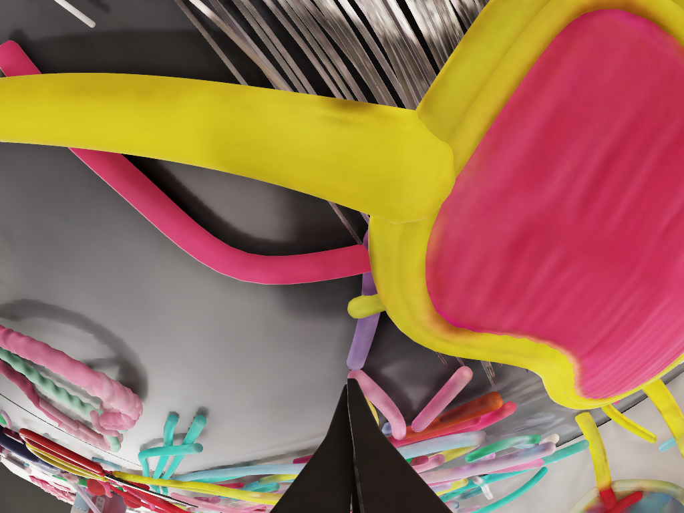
The estimated distance from the curved dark pink strand at (x=335, y=264) to the light blue strand at (x=424, y=448) is 10.4 cm.
The light blue strand at (x=424, y=448) has a depth from the camera of 13.5 cm.
The z-distance from the camera to the spot at (x=506, y=455) is 14.3 cm.
